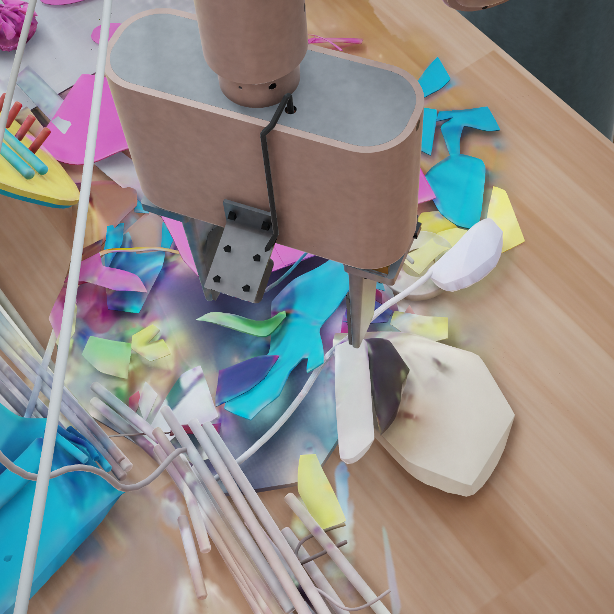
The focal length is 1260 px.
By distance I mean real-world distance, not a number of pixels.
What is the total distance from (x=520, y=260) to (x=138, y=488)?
32.1cm

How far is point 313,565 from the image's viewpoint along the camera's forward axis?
2.527 ft

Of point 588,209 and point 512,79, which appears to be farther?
point 512,79

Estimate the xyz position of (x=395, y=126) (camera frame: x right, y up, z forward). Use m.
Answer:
(0.039, 0.079, 0.550)

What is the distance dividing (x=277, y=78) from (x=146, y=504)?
0.363 metres

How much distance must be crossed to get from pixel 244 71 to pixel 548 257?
403 mm

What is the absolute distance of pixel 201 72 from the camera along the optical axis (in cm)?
57.4

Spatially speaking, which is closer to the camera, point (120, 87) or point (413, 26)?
point (120, 87)

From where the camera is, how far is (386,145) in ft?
1.786

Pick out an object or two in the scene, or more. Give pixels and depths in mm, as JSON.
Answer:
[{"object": "green paper scrap", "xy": [214, 317], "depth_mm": 838}, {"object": "long thin white rod", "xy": [24, 588], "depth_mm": 348}, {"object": "blue paper offcut", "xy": [466, 194], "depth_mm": 910}, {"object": "torn blue paper", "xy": [321, 301], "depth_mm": 849}, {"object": "translucent blue-grey strip", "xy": [38, 89], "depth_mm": 1011}]

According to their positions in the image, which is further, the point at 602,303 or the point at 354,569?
the point at 602,303

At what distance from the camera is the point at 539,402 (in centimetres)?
82.1

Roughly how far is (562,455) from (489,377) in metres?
0.068

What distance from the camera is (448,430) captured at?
78.4 centimetres

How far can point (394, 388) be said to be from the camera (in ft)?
2.563

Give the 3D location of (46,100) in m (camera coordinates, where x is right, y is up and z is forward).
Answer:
(-0.208, 0.165, 1.004)

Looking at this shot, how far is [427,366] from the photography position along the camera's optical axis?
2.666ft

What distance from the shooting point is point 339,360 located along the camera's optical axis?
79.3 cm
